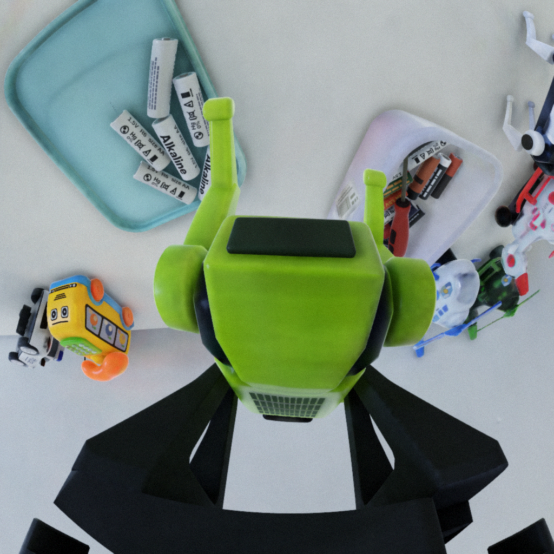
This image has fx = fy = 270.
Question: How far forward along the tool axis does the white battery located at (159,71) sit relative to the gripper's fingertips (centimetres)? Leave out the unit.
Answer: 6

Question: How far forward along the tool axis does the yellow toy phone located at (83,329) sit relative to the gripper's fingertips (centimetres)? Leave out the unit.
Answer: 9

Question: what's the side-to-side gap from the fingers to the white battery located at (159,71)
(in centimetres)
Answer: 7 to the left

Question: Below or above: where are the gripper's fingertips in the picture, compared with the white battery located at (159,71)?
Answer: below

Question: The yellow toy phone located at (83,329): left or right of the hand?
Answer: left

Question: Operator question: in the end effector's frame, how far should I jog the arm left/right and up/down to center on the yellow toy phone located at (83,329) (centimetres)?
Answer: 21 to the left; 7 down

